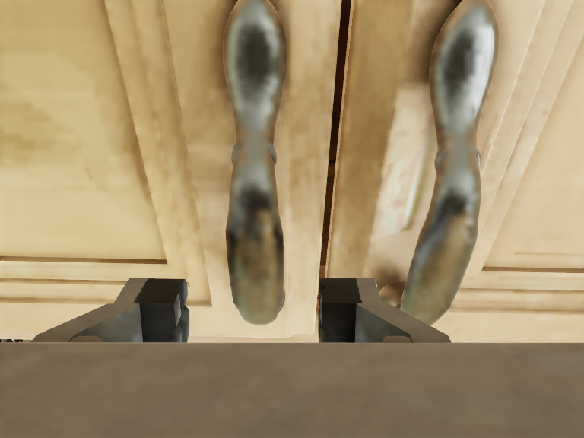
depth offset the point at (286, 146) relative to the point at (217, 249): -0.04 meters
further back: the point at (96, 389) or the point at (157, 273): the point at (157, 273)
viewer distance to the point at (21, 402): 0.09 meters
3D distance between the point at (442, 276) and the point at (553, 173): 0.06 meters
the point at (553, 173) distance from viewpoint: 0.18 meters
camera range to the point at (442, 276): 0.15 meters
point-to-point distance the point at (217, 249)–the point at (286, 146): 0.05 meters
